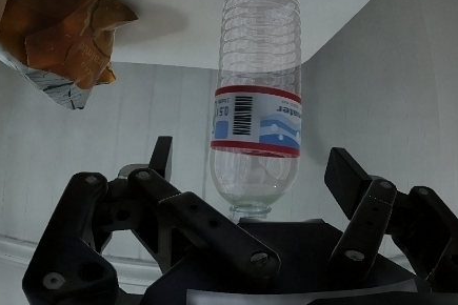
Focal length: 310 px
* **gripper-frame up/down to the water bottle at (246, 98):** 2.0 cm up.
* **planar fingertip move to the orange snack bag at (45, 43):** 16.4 cm left and 5.3 cm up.
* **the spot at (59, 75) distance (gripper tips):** 19.7 cm.
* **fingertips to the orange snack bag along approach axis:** 9.7 cm.
